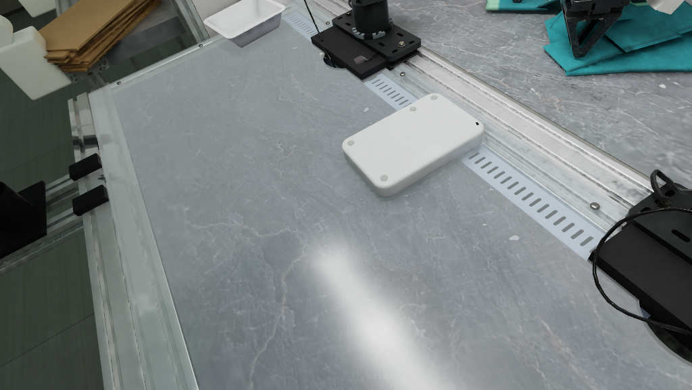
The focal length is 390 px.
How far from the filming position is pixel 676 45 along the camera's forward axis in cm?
54.7

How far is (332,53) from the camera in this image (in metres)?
0.698

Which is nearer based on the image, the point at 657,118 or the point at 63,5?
the point at 657,118

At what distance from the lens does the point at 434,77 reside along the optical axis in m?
0.623

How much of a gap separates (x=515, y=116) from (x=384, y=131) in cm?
18.4

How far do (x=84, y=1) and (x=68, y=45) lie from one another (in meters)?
0.264

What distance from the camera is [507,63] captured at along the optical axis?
0.608 meters

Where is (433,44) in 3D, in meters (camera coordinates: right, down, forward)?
(0.154, -0.265, 0.682)

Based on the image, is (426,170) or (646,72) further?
(646,72)

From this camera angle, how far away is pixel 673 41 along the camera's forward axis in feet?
1.812

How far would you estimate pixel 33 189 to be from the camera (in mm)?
623

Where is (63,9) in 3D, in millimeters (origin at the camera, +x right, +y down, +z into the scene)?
(-868, -569, 1187)

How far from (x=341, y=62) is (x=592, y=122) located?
400mm

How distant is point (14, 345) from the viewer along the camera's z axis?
135.7 cm

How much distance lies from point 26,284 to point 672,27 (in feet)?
6.795

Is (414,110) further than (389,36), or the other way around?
(389,36)

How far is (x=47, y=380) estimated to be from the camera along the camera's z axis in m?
1.250
